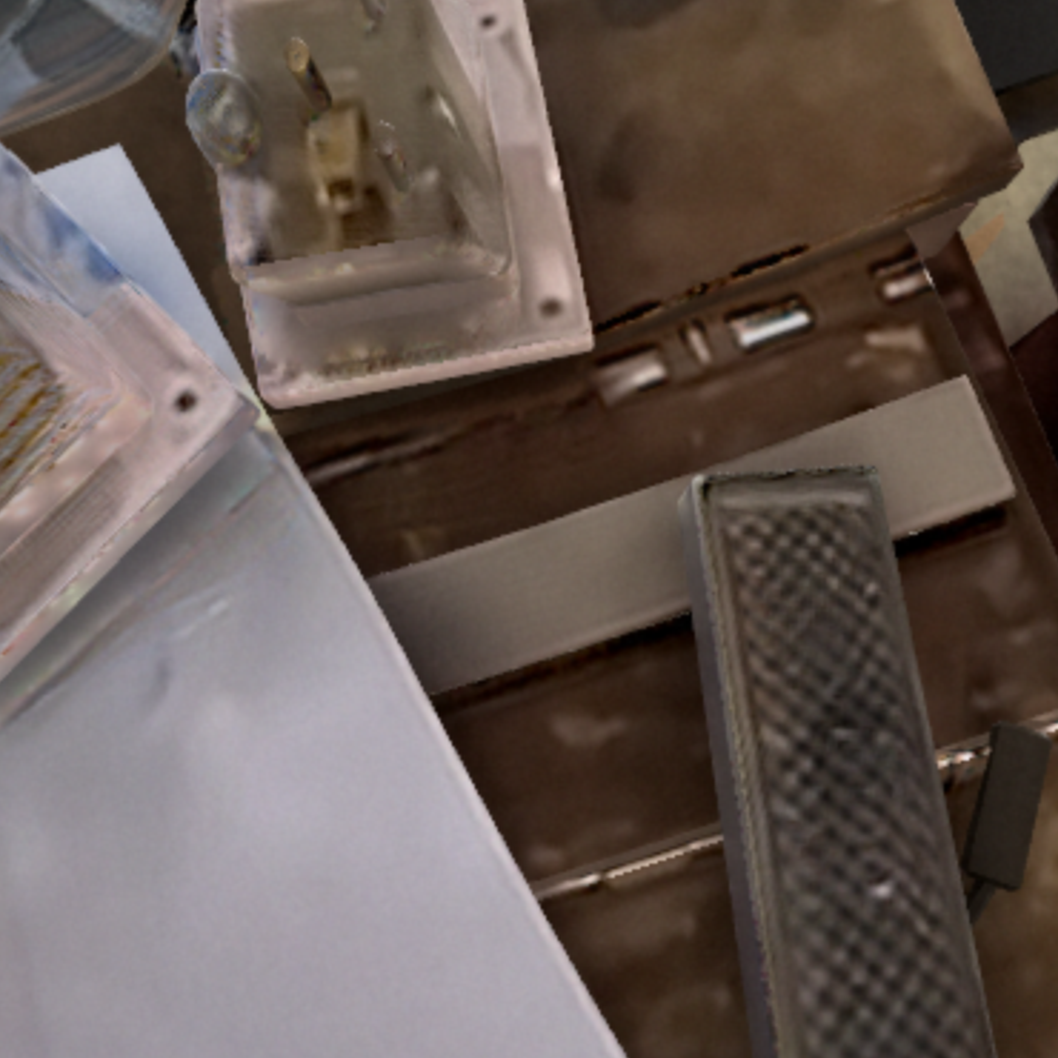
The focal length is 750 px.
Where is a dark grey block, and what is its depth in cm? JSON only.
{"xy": [1010, 802], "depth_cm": 12.2}
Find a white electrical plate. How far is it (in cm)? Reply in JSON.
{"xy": [361, 190], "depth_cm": 11.4}
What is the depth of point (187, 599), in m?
0.126
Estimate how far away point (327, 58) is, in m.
0.116
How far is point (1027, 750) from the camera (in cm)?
12.4
